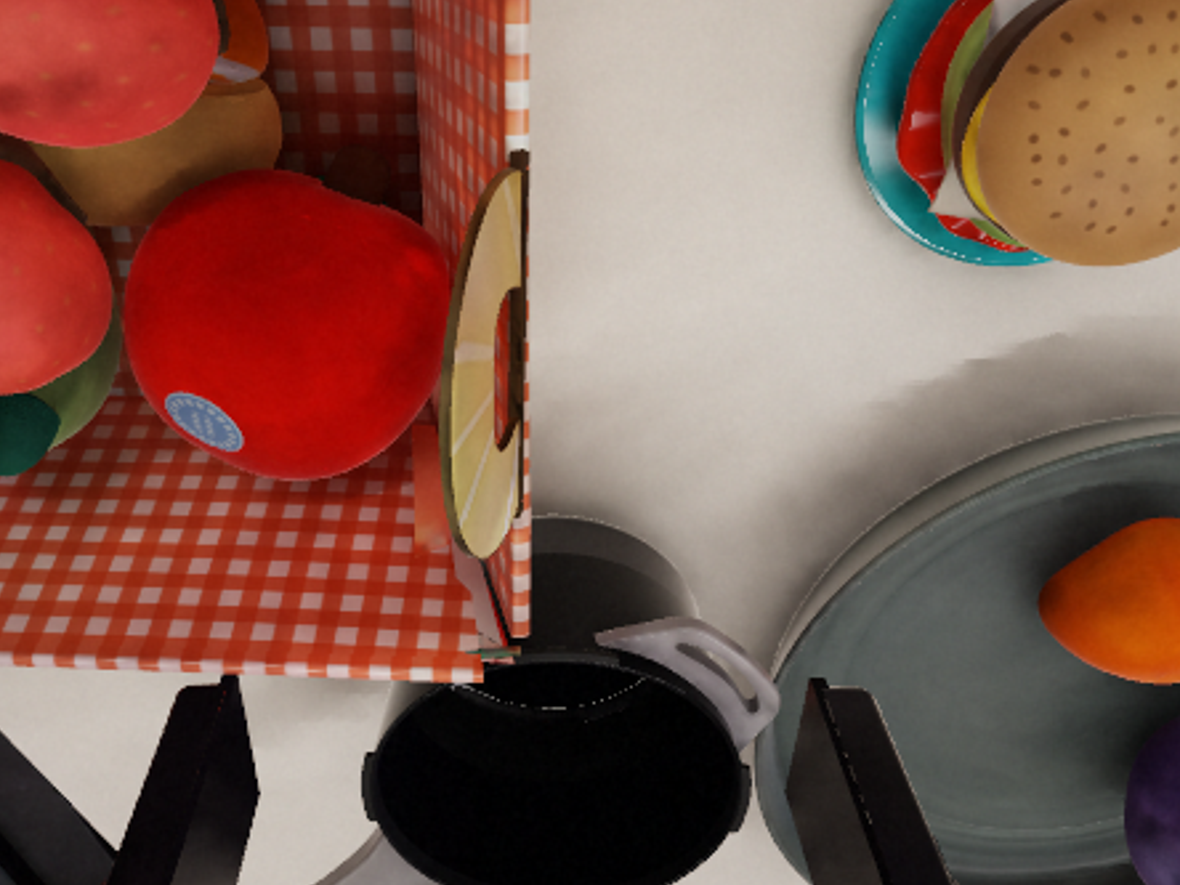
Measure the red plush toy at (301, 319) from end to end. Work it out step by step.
Physical span ≈ 7.8 cm
Opposite edges: (130, 360), (448, 284)
Apparent span = √((448 - 130)² + (360 - 284)²) = 327 px
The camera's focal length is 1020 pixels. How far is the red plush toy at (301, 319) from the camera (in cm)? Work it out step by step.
Distance = focal length · physical span / apparent span = 1020 · 7.8 / 327 = 24.3 cm
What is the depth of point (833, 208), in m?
0.296
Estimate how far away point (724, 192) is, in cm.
29.4
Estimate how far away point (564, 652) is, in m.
0.277
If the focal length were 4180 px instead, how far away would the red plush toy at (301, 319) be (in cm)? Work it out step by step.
Distance = focal length · physical span / apparent span = 4180 · 7.8 / 327 = 99.7 cm
